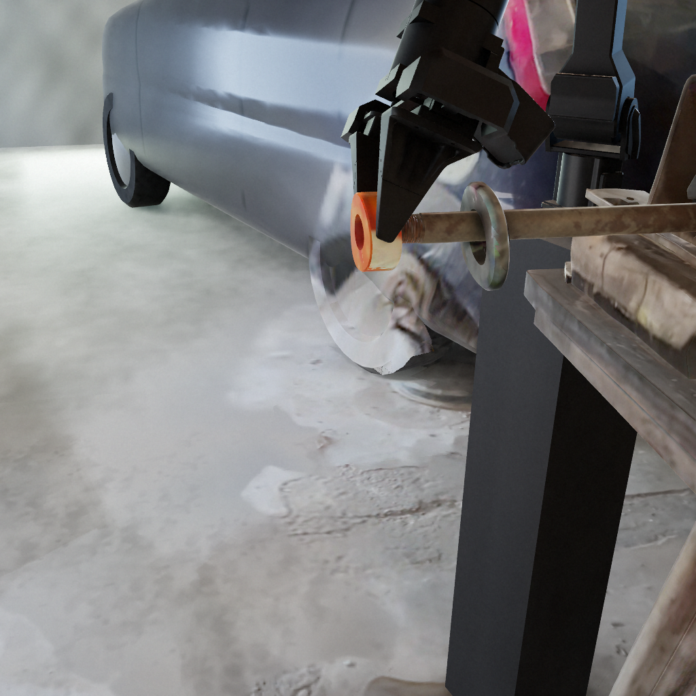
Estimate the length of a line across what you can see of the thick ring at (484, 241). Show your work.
Actual size ≈ 7.0 cm
Edge pixels: (484, 183), (484, 289)
Size in pixels = 289 - 183 = 106 px
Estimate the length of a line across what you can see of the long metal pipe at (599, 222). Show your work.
Actual size ≈ 2.0 cm
Edge pixels: (599, 206), (600, 235)
Size in pixels = sqrt((600 - 599)^2 + (235 - 206)^2) = 29 px
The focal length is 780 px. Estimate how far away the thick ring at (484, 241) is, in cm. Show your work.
Distance from the camera = focal length * actual size / size in pixels = 780 * 7.0 / 106 = 51.5 cm
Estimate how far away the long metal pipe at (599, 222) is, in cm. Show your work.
Distance from the camera = focal length * actual size / size in pixels = 780 * 2.0 / 29 = 53.8 cm
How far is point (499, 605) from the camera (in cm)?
100.6
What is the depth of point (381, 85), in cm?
51.4
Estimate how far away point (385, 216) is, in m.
0.478
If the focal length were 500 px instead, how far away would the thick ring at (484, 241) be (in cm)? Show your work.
Distance from the camera = focal length * actual size / size in pixels = 500 * 7.0 / 106 = 33.0 cm
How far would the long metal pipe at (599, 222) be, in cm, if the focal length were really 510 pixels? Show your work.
Distance from the camera = focal length * actual size / size in pixels = 510 * 2.0 / 29 = 35.2 cm
